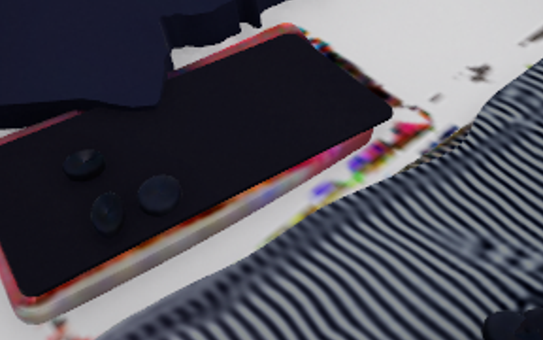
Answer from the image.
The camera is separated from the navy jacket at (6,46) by 9.2 in.
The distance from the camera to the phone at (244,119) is 9.0 in.
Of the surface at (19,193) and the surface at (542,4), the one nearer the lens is the surface at (19,193).
